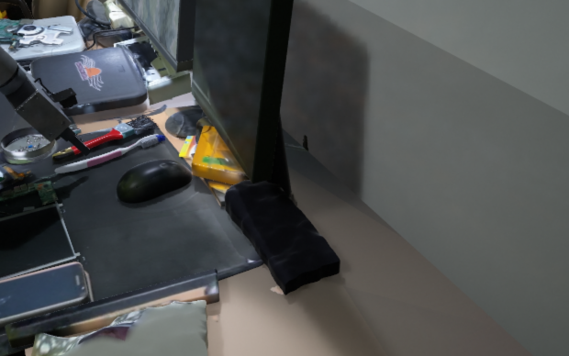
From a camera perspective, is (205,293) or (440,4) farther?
(205,293)

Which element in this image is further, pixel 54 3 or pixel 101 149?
pixel 54 3

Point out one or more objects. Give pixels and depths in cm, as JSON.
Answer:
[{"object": "green laptop motherboard", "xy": [5, 35], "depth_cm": 154.1}, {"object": "red paintbrush", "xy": [122, 131], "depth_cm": 121.2}, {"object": "black mouse", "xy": [139, 181], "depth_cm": 104.9}]

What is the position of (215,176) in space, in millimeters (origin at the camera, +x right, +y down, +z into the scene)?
(-109, -2, 1075)

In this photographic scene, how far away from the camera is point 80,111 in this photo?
127.3 cm

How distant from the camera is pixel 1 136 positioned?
48.97 inches

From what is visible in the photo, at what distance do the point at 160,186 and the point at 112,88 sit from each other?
347 mm

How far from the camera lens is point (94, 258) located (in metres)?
0.95

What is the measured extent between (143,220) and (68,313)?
21.8cm

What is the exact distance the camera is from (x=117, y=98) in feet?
4.23

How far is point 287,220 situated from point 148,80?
0.54 meters

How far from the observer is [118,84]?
133.2 centimetres

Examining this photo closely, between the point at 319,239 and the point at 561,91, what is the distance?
1.305ft

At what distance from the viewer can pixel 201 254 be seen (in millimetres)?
949

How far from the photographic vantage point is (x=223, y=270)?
920mm

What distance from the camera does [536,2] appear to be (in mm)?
640

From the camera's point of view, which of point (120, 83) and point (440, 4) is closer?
point (440, 4)

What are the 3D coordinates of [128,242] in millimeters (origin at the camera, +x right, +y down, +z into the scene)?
(-224, 93, 975)
